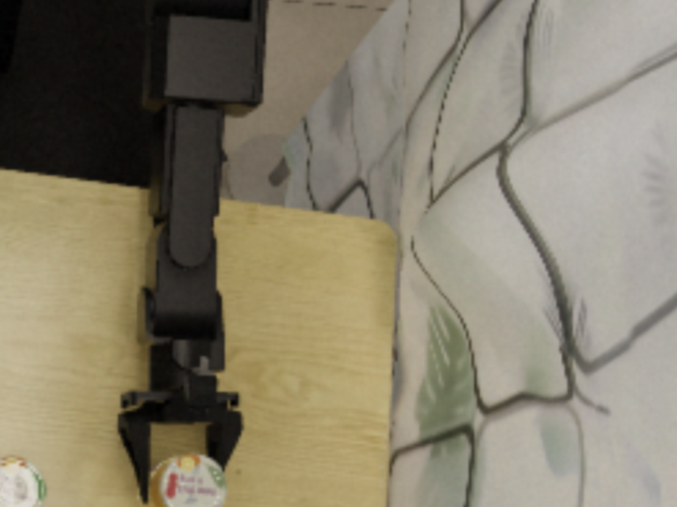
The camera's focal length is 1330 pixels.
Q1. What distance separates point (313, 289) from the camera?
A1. Point (313, 289) lies at roughly 1.38 m from the camera.

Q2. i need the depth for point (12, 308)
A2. Point (12, 308) has a depth from the camera of 1.28 m.

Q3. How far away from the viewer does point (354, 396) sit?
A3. From where the picture was taken, point (354, 396) is about 1.36 m away.

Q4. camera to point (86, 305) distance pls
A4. Along the camera's viewing axis, point (86, 305) is 1.30 m out.

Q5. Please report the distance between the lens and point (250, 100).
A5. In this image, the depth of point (250, 100) is roughly 1.23 m.

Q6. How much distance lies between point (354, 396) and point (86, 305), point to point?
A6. Going straight from point (354, 396) to point (86, 305) covers 0.29 m.

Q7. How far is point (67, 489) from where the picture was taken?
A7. From the lens, point (67, 489) is about 1.25 m away.

